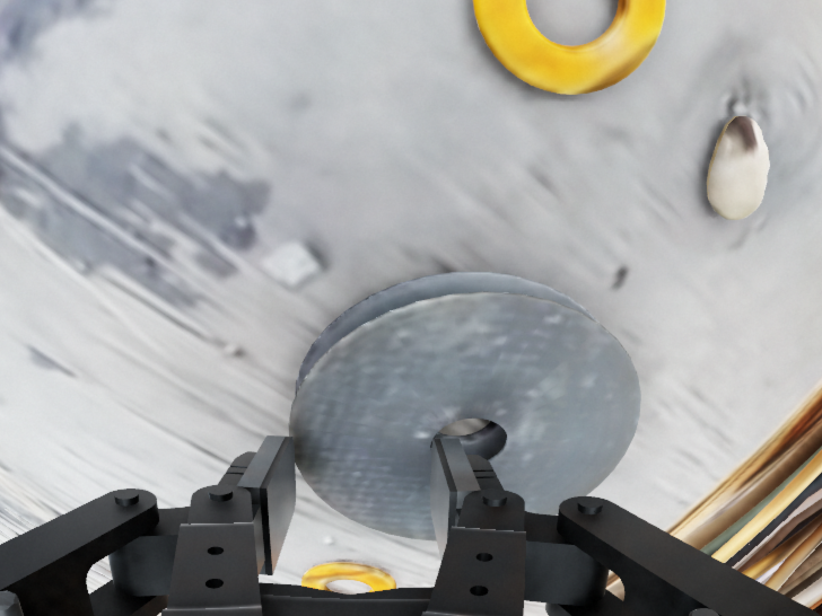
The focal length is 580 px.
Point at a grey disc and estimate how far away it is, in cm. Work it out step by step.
Location: (562, 443)
Edge pixels: (294, 450), (637, 375)
Size in the image = √((637 - 294)² + (450 - 375)²) = 351 px
Real size ≈ 9.3 cm
Distance from the camera = focal length · real size / size in the image = 580 · 9.3 / 351 = 15.4 cm
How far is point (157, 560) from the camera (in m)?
0.10
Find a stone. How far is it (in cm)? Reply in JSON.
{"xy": [729, 190], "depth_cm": 11.4}
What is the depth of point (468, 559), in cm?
7.6
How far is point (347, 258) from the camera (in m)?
0.14
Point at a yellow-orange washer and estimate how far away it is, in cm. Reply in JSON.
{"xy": [574, 66], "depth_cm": 10.7}
